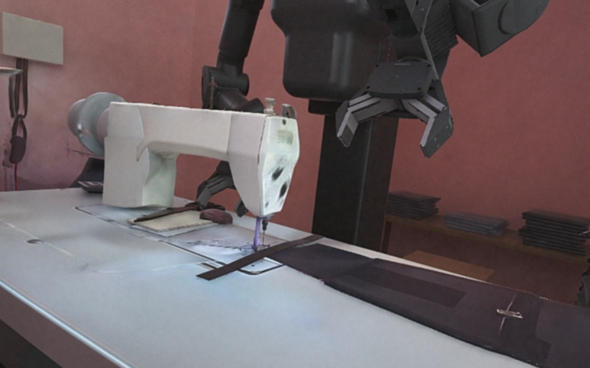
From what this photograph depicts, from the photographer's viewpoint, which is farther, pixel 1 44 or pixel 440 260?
pixel 440 260

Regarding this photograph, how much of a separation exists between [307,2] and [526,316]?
0.726 meters

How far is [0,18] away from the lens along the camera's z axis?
47.66 inches

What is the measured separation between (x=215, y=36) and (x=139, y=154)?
3.968ft

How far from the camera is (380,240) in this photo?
1.244 metres

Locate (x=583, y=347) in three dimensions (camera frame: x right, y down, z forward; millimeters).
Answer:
(317, 179, 449)

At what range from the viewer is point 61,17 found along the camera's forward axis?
53.48 inches

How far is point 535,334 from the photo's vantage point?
1.541 ft

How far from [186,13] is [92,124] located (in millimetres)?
1006

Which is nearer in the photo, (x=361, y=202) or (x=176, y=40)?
(x=361, y=202)

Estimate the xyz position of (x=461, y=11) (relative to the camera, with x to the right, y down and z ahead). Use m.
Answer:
(0.209, -0.216, 0.537)

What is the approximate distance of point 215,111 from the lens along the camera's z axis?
684 millimetres

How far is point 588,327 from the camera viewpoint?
1.652 ft

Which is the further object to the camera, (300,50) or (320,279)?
(300,50)

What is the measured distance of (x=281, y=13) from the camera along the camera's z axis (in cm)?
95.9

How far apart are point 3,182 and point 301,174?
157.1 centimetres

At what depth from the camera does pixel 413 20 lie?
0.496 m
